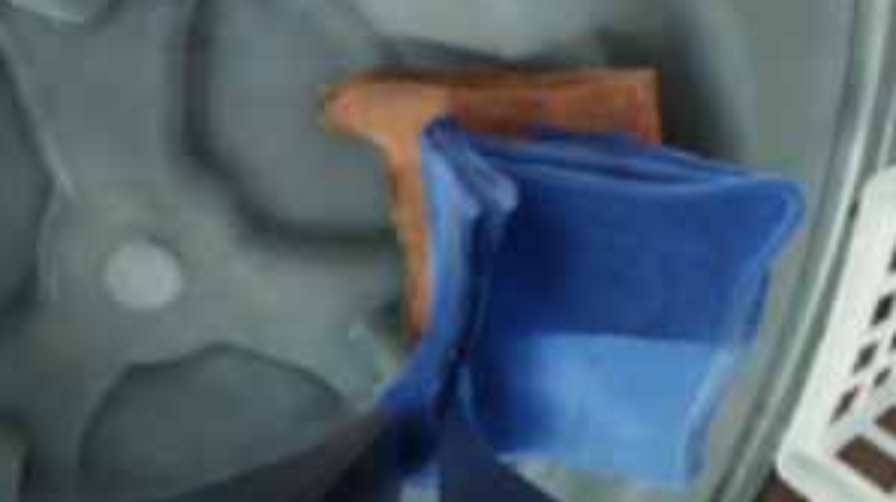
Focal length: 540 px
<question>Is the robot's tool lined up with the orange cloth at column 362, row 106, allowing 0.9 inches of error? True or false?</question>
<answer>false</answer>
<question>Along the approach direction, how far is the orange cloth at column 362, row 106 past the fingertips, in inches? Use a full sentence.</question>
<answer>Counting only the direction the gripper points, the orange cloth at column 362, row 106 is ahead of the jaw tips by 2.4 inches.</answer>
